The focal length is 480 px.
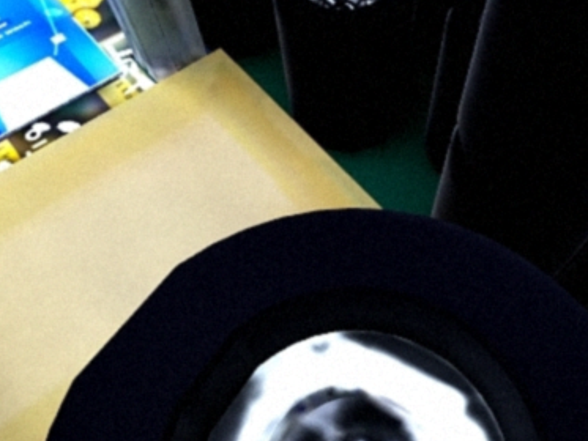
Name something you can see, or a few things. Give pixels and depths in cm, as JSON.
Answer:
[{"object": "black cylinder", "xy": [346, 73], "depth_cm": 30.8}]

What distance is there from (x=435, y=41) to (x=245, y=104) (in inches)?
7.26

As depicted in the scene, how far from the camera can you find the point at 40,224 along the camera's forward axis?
331 mm

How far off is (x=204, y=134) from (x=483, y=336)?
31.2cm

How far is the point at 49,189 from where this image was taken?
345 mm

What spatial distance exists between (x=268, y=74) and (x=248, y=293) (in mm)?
374

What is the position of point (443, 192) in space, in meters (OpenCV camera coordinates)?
(0.082, -0.014, 0.253)

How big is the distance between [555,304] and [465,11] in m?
0.260

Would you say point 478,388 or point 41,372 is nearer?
point 478,388

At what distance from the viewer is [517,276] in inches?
2.80

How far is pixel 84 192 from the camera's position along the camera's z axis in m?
0.340

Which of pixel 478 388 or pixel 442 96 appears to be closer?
pixel 478 388

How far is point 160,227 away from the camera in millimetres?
319

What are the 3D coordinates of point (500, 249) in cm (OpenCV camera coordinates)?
(3.5, 0.5, 7.5)

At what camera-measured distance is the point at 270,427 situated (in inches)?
3.05

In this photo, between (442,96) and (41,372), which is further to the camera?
(442,96)

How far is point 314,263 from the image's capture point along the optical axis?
0.077m

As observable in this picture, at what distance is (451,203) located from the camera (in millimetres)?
243
